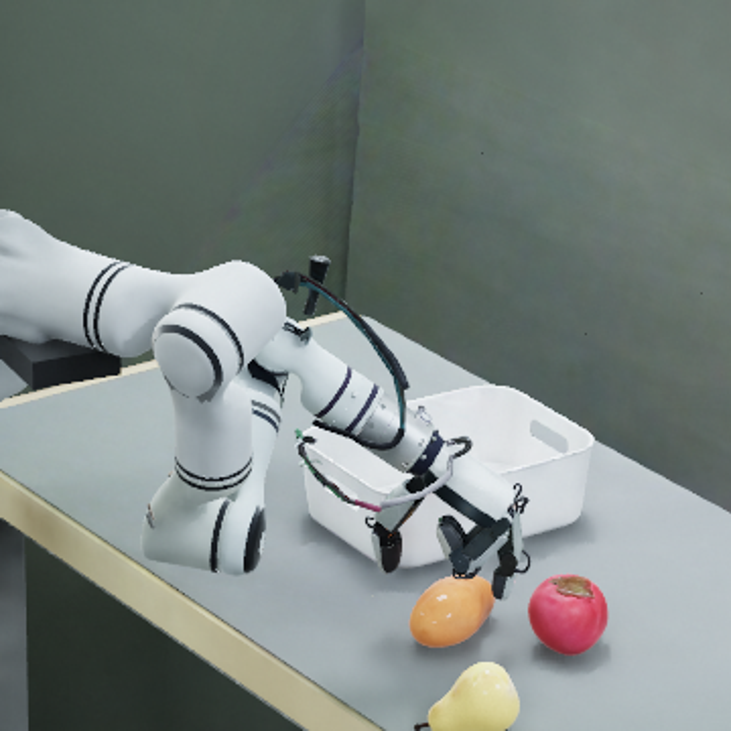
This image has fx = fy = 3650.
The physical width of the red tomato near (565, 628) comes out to 0.08 m.
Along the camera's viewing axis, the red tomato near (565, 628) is 3.61 m out.
